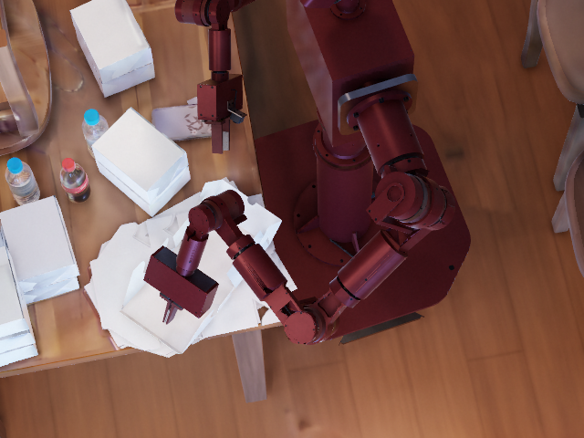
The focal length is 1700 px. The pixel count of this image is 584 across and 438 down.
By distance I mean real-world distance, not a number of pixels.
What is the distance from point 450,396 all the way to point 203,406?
2.036ft

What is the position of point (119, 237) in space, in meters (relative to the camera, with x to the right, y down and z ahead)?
(-0.368, 0.040, 3.641)

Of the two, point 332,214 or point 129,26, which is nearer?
point 129,26

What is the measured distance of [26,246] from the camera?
3497 mm

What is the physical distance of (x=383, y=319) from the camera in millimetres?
4119

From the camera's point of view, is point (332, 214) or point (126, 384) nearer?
point (332, 214)

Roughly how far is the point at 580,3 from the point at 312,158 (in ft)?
2.503

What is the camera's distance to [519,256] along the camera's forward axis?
4420 millimetres

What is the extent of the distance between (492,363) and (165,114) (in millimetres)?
1138

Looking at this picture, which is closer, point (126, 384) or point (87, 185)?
point (87, 185)

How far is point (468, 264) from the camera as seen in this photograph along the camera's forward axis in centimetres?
441.5

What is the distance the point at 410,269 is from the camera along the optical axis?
163.99 inches

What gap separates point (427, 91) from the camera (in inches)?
181.23

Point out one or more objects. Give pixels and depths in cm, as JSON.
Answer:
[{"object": "flat sheet", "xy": [193, 200], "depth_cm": 367.6}, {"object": "cola bottle", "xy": [80, 193], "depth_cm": 363.1}]

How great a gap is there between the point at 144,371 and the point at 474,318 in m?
0.854

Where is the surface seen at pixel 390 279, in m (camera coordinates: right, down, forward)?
(0.239, 0.148, 4.157)

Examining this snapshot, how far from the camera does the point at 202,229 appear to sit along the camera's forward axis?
328.8 cm

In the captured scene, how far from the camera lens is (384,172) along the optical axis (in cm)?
316.3
